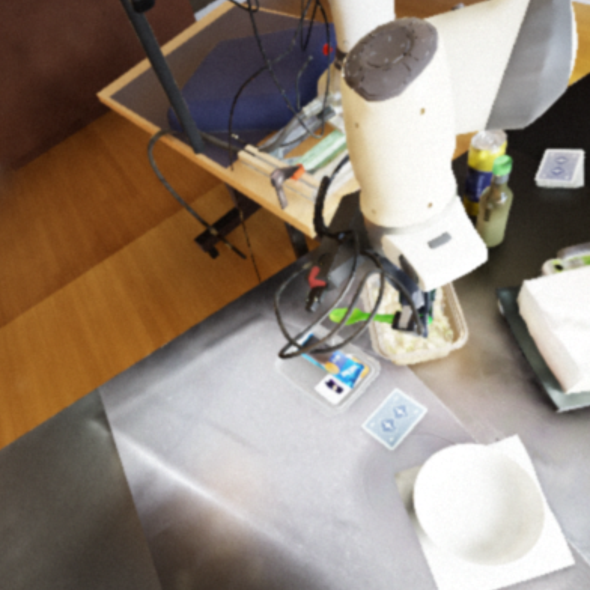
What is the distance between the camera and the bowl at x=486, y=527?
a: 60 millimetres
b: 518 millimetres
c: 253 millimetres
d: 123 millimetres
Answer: b
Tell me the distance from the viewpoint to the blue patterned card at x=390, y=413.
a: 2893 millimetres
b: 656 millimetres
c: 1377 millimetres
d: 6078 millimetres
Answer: b
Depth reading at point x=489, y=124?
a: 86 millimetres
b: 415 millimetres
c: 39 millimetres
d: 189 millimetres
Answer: b
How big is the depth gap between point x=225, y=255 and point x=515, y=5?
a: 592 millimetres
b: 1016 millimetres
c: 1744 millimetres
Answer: c
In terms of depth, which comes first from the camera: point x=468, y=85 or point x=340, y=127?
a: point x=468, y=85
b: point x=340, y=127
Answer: a
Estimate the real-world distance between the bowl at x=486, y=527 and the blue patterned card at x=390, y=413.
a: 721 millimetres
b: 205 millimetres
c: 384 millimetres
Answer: b
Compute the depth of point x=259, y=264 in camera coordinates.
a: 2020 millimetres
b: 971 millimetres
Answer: a
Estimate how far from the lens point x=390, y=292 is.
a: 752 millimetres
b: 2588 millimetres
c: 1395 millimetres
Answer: a
